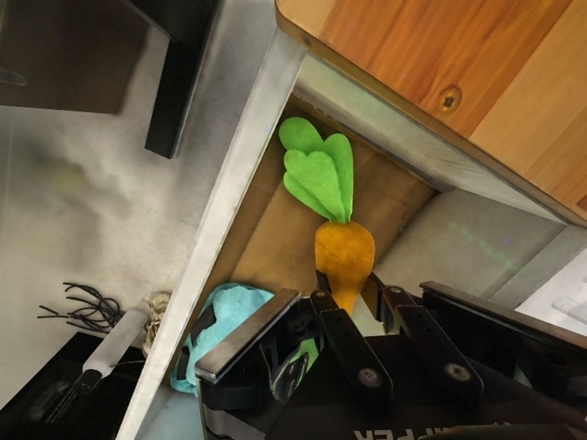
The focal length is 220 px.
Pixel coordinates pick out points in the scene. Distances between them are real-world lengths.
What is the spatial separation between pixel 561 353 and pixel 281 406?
9.3cm

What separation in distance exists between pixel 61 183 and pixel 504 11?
918 millimetres

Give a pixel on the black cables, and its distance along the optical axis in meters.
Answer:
(85,319), 0.810 meters

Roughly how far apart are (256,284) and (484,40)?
194mm

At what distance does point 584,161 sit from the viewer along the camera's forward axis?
3.21 inches

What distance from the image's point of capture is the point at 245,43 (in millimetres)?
519

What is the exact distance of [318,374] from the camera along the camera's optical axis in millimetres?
72

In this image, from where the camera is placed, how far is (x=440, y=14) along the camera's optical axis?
0.062m

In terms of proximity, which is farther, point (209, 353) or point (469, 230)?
point (469, 230)

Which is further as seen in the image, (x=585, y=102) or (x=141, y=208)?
(x=141, y=208)

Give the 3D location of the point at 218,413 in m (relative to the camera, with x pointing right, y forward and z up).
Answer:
(-0.024, 0.068, -0.061)

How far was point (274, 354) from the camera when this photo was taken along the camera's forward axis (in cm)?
9.5

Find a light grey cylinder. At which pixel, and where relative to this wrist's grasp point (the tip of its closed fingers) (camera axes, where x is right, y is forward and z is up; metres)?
[97,359], offset (-0.611, 0.470, -0.364)

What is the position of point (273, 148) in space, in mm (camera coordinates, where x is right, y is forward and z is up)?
(-14, 148, 49)

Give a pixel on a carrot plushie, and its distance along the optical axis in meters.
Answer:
(319, 162), 0.131 meters

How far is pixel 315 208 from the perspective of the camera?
14.7cm

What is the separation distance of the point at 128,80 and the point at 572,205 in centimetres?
76.1

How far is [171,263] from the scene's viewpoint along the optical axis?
74.5cm

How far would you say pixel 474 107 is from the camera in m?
0.072

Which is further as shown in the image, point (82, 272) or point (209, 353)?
point (82, 272)
